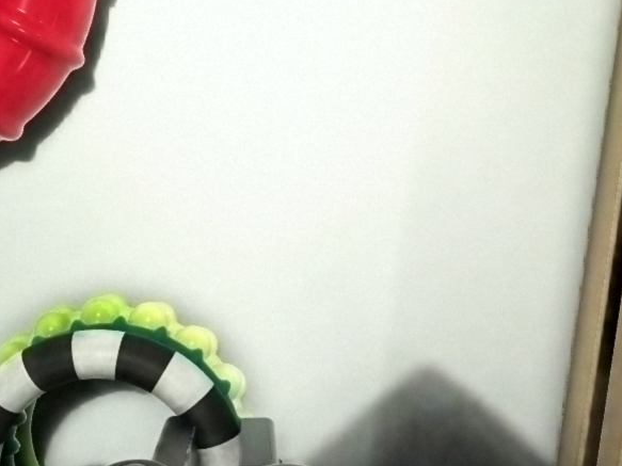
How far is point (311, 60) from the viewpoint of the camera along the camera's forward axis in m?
0.205

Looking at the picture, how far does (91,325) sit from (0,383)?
0.028 meters

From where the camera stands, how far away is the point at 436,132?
8.18 inches

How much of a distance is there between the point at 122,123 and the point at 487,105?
0.293 feet

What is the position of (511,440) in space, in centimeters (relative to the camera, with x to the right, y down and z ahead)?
(5.0, 5.2, 21.3)

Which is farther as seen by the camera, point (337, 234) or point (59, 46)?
point (337, 234)

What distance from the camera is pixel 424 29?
206 millimetres

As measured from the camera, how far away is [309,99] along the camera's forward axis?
0.205m

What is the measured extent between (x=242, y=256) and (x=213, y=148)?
0.027m

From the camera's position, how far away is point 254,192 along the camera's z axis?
206 millimetres

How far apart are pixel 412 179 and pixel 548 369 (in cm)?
5.9

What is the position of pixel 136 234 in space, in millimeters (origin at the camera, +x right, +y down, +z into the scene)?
(-43, 0, 204)

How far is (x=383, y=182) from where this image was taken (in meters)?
0.208

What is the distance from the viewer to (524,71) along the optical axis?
0.208 meters

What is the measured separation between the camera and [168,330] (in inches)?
7.70

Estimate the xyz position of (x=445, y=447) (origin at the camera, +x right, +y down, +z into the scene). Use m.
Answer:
(0.034, 0.054, 0.212)

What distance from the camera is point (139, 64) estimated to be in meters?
0.202

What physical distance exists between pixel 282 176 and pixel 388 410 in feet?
0.211

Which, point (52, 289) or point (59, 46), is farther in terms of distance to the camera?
point (52, 289)

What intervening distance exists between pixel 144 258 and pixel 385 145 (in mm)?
66
